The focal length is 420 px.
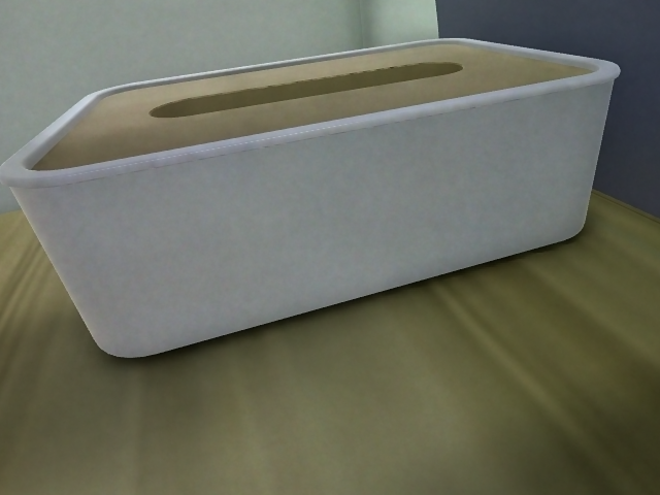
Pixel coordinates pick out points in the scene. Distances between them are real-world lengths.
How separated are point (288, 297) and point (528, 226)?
0.085m

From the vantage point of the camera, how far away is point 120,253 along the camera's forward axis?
0.356 ft

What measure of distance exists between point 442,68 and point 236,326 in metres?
0.135

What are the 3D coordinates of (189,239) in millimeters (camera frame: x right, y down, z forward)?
(-37, -2, 111)

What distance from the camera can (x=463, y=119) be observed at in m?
0.115

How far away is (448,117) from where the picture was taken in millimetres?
113

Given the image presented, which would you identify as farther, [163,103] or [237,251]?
[163,103]

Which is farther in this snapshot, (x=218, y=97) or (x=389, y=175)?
(x=218, y=97)

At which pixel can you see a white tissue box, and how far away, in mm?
[327, 205], 117 mm

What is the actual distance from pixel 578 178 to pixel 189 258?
0.410 ft

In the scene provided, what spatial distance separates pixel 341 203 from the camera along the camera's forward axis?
4.63 inches

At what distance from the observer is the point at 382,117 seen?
0.108 metres

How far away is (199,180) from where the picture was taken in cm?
10.5

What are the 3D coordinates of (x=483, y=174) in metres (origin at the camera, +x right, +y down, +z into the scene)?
(0.047, -0.022, 0.125)

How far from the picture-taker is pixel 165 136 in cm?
12.3

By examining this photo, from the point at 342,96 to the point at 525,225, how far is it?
2.99 inches

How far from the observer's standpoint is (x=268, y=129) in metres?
0.117

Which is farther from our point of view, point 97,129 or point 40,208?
point 97,129
